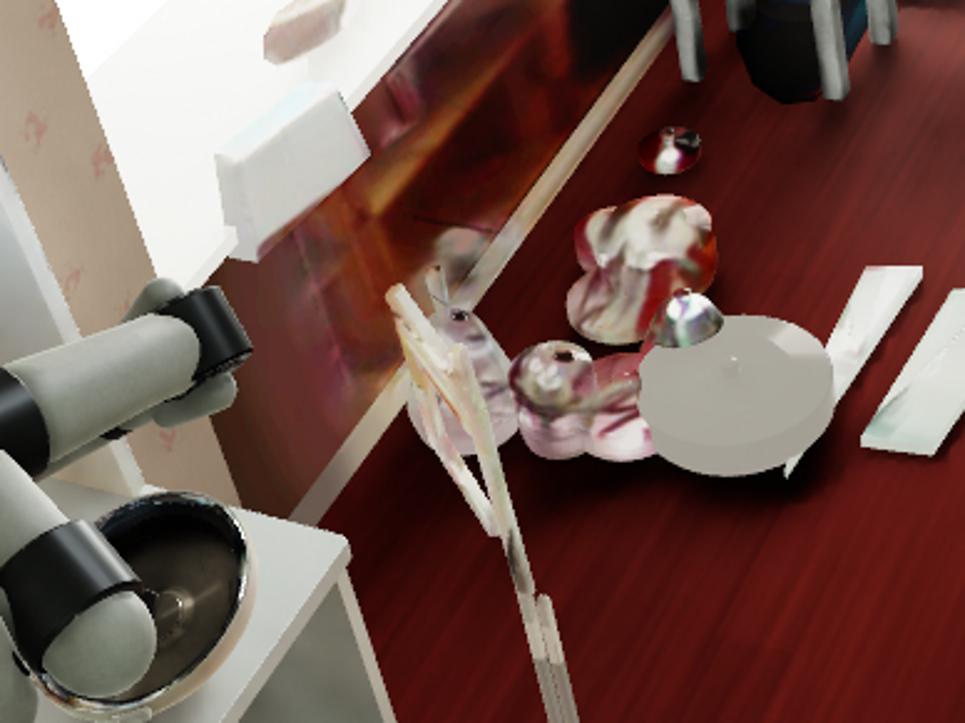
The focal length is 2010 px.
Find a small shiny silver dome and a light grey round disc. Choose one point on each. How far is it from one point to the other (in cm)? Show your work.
Small shiny silver dome: at (685, 306), depth ≈ 329.8 cm
Light grey round disc: at (705, 401), depth ≈ 318.5 cm
Difference in the image plane ≈ 15.7 cm
Depth difference = 329.8 - 318.5 = 11.3 cm
Total distance = sqrt(difference in the image plane^2 + depth difference^2) = sqrt(15.7^2 + 11.3^2) = 19.3 cm
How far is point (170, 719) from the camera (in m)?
2.02
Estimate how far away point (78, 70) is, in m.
2.56
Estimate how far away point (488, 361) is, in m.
3.27
